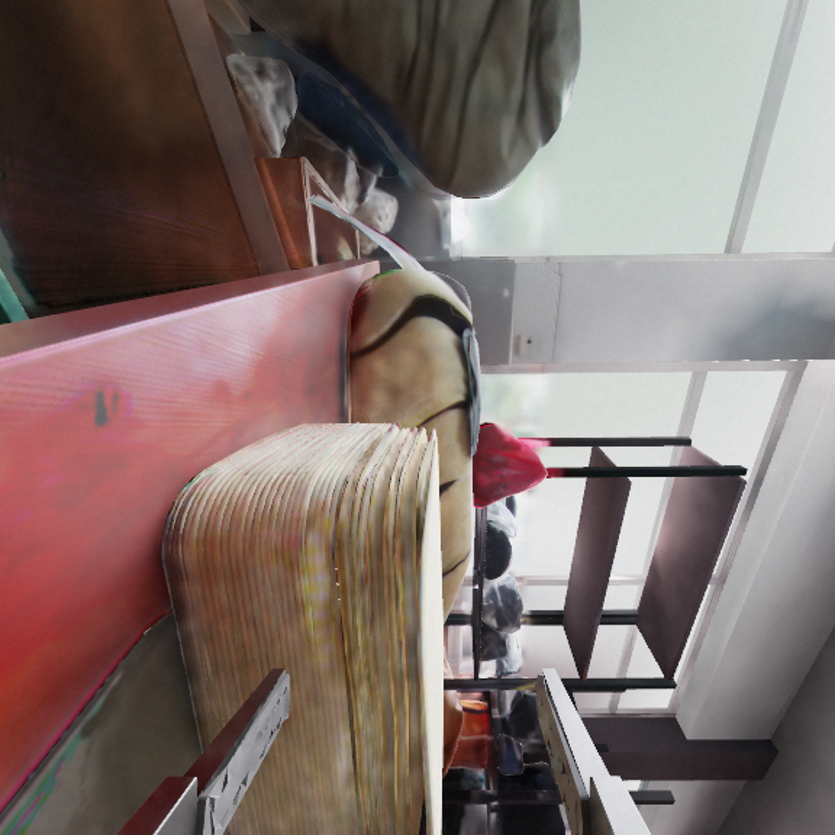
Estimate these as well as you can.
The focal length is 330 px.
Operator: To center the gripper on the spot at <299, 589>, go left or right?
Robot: It's left for the spot at <299, 589>.
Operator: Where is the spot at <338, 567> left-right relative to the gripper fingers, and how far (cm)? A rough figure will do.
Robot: 4 cm left or so.
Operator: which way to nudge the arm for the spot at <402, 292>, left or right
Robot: left
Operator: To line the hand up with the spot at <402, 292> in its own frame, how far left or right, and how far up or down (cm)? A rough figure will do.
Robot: The gripper should go 5 cm left and 27 cm up.
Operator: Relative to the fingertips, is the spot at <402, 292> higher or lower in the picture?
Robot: In the picture, the spot at <402, 292> appears higher than the fingertips.
